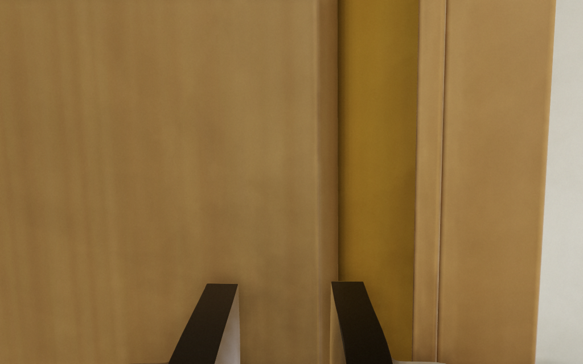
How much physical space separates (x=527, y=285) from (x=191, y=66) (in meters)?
0.092

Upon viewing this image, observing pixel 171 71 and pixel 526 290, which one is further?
pixel 171 71

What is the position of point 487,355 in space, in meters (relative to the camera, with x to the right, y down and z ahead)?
(0.042, 0.037, 0.105)

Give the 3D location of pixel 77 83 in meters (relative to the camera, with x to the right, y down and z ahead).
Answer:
(-0.060, -0.028, 0.137)

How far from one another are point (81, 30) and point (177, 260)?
6.8 cm

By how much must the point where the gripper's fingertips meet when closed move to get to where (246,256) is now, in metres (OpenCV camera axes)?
(-0.010, -0.013, 0.021)

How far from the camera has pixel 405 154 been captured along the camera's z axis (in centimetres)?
12.5

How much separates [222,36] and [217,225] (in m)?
0.047

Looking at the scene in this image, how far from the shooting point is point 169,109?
127 mm

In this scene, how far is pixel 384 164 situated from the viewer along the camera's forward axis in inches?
5.01

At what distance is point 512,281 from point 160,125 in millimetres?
92

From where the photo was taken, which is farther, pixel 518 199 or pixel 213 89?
pixel 213 89

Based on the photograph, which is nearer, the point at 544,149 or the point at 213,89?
the point at 544,149

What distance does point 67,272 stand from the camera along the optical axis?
14.9cm

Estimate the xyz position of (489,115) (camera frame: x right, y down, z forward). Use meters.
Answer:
(0.040, -0.013, 0.099)

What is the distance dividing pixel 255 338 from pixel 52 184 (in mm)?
76

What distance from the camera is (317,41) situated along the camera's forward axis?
0.111m

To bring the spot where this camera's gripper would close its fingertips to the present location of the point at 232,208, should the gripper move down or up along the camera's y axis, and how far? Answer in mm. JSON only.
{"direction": "up", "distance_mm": 26}

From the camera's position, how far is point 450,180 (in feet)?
0.339

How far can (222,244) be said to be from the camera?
0.416ft

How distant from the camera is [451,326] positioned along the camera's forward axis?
0.353 ft

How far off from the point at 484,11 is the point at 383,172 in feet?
0.152

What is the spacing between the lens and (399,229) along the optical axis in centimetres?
12.8

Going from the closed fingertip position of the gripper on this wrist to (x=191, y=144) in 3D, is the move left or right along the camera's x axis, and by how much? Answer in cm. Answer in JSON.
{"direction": "left", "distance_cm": 2.4}

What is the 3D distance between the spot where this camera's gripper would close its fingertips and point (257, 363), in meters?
0.029
